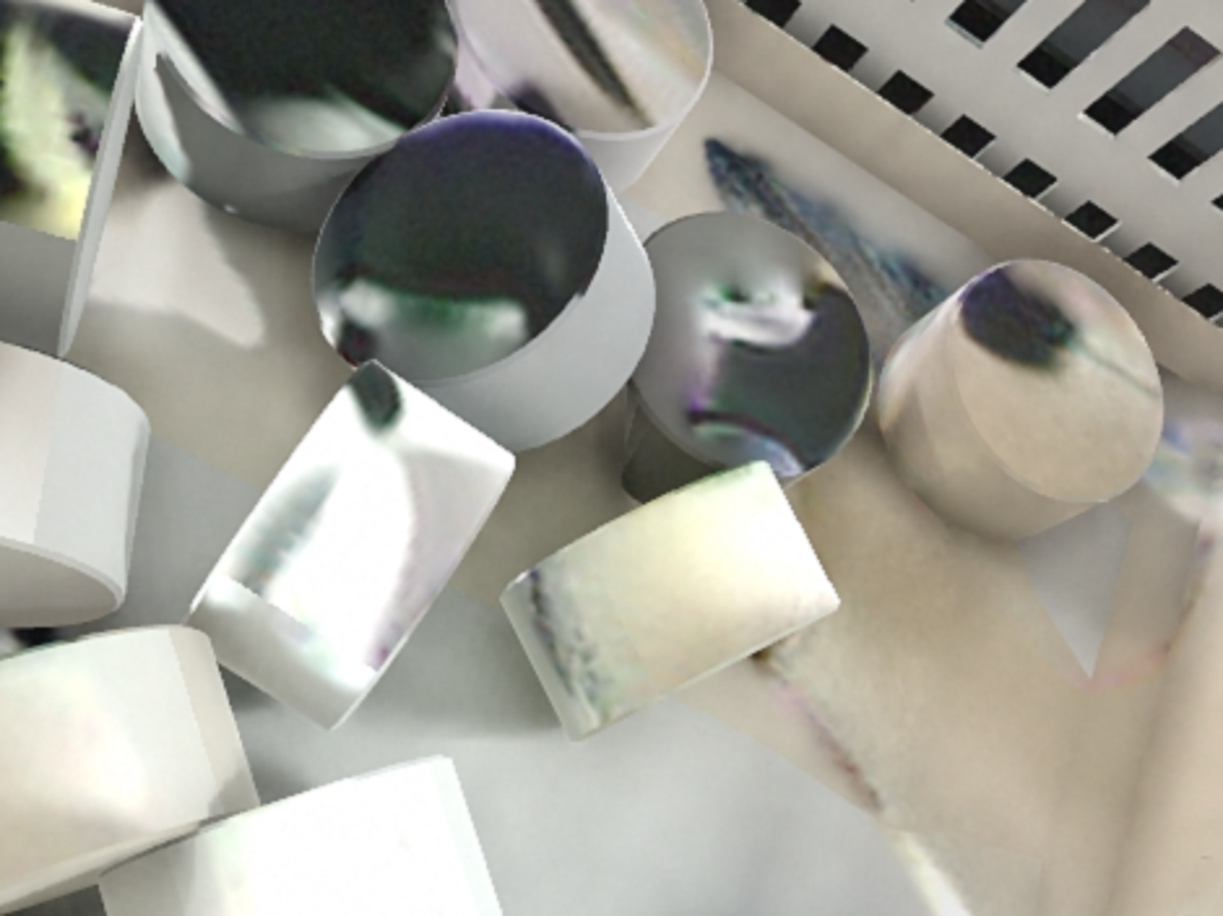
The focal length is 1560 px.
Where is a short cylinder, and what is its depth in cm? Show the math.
Location: (498, 240)
Endpoints: (346, 187), (644, 349)
Size in pixels = √((644 − 346)² + (349 − 187)²) = 339 px
Physical size ≈ 6.0 cm
Distance = focal length × physical size / size in pixels = 1560 × 6.0 / 339 = 27.6 cm
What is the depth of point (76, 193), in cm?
22.7
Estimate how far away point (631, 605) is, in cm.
24.9
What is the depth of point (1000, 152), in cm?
33.5
